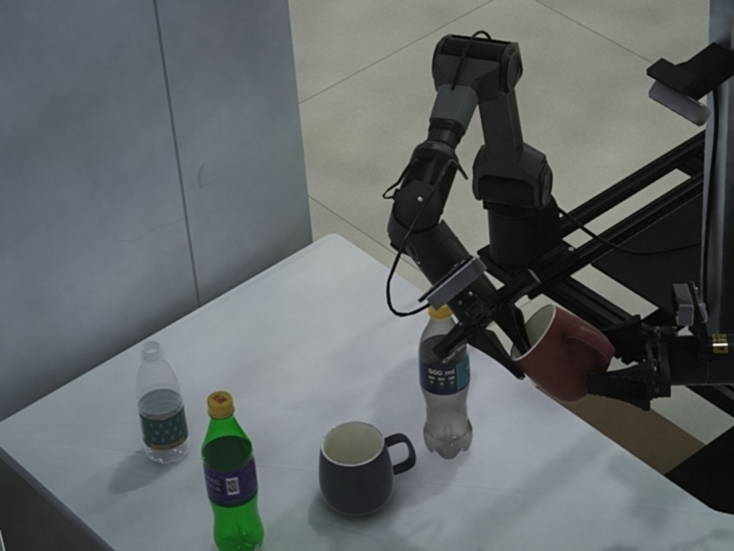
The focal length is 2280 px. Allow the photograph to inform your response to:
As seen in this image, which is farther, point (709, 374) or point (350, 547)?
point (350, 547)

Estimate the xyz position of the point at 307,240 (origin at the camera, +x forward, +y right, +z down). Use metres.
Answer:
(3.318, -0.086, -0.051)

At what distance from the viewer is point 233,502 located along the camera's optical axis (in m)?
2.690

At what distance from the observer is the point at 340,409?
2.961 meters

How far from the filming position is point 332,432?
9.221 feet

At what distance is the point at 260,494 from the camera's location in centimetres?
284.9

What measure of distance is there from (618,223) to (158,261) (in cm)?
64.6

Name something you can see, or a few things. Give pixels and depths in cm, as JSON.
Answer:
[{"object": "green soda bottle", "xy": [241, 488], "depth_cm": 268.1}, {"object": "red mug", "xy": [559, 366], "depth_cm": 254.3}, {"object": "dark blue mug", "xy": [353, 464], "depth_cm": 275.2}, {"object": "clear water bottle", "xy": [163, 394], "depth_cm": 282.7}]

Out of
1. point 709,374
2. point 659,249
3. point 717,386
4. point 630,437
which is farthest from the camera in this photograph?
point 630,437

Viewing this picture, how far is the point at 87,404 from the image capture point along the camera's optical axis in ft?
9.847

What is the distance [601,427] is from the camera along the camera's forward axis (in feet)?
12.856

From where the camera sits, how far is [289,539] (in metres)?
2.785

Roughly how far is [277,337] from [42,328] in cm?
31.7

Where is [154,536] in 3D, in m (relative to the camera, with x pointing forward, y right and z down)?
(2.804, -0.261, 0.320)

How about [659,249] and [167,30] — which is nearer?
[167,30]

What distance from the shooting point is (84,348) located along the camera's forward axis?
3064mm

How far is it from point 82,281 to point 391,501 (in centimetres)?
52.1

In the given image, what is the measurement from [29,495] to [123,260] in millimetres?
352
